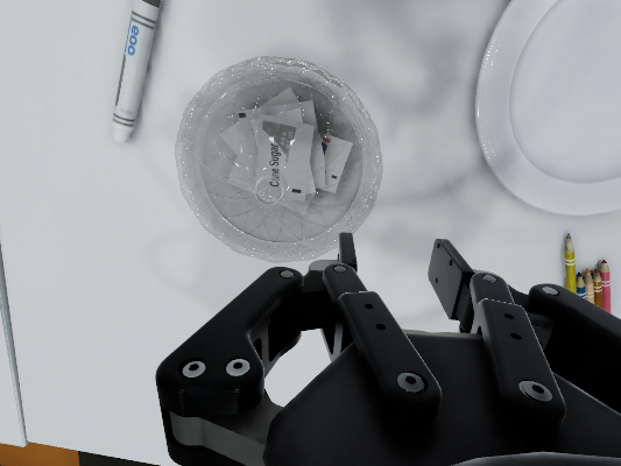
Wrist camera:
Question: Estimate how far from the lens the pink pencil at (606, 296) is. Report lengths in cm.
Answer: 29.4

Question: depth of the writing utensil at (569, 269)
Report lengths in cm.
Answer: 28.6

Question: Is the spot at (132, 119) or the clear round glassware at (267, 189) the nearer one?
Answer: clear round glassware at (267, 189)

